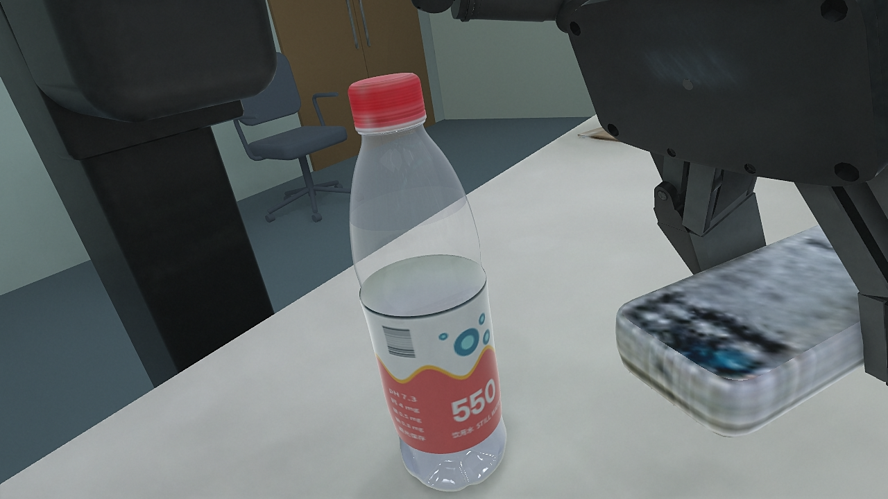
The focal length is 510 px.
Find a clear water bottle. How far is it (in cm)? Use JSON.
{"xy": [399, 215], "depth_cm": 21.9}
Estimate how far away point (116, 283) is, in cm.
65.9
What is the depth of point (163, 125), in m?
0.54
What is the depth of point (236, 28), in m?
0.45
